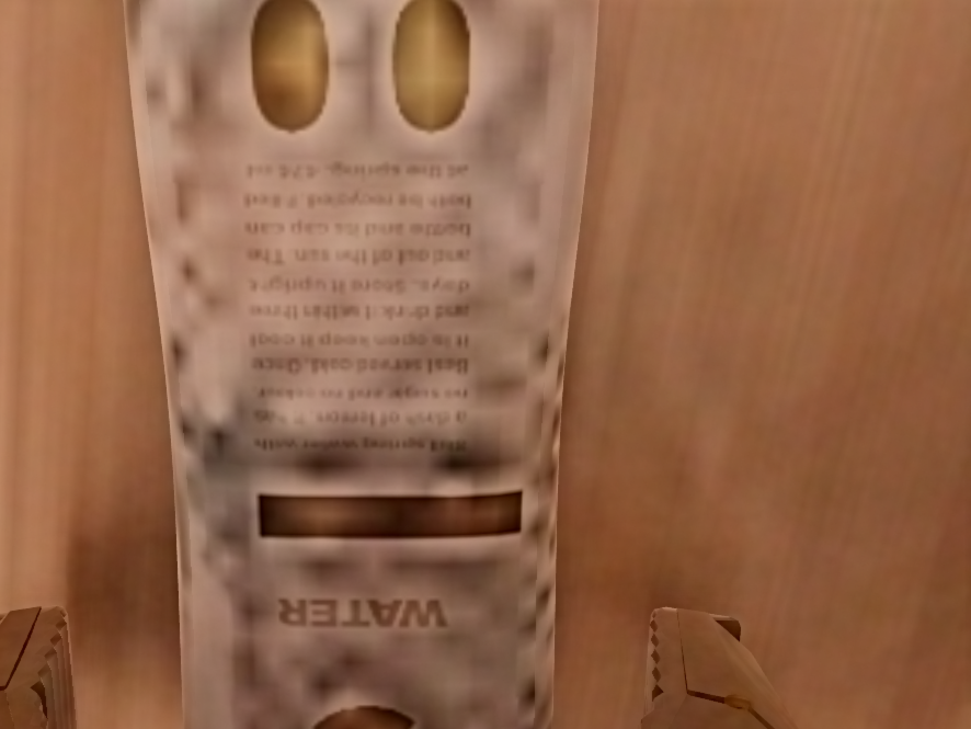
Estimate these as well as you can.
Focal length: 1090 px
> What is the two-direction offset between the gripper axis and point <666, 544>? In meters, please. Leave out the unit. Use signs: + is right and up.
[0.056, 0.013]
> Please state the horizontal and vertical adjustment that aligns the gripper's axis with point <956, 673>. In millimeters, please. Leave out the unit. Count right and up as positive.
[114, -14]
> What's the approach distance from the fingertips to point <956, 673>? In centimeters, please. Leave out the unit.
2.1
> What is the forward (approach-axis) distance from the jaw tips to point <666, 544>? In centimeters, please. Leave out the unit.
2.1
